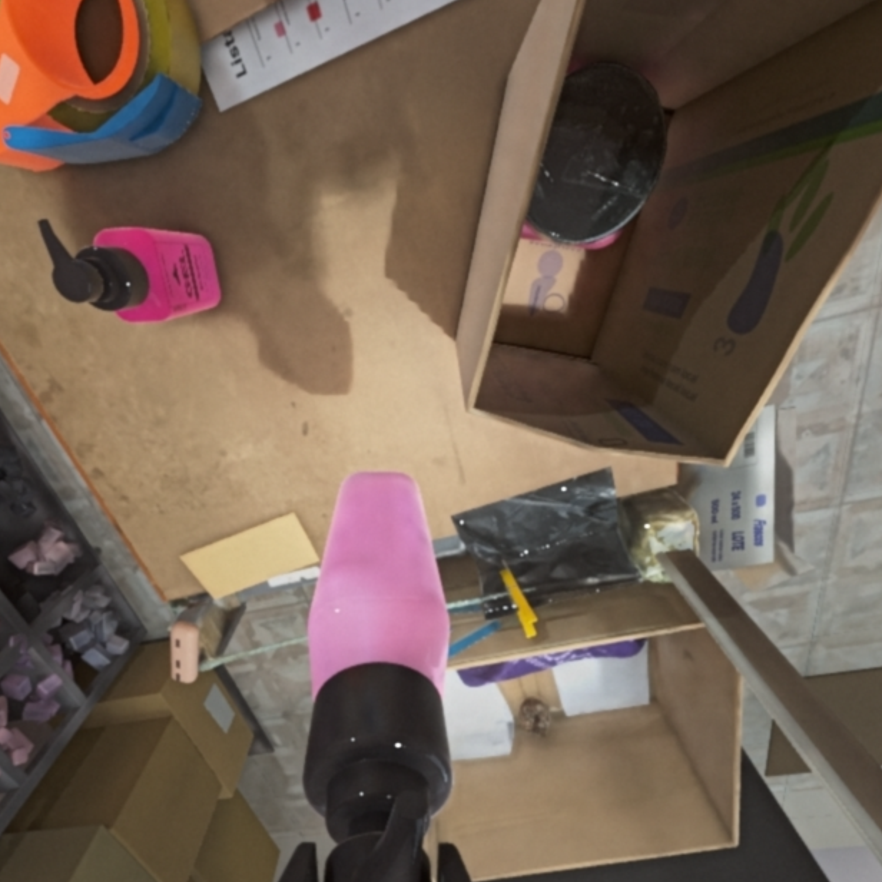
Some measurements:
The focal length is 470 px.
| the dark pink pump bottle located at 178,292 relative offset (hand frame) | left: 15 cm / up: 13 cm / forward: 29 cm |
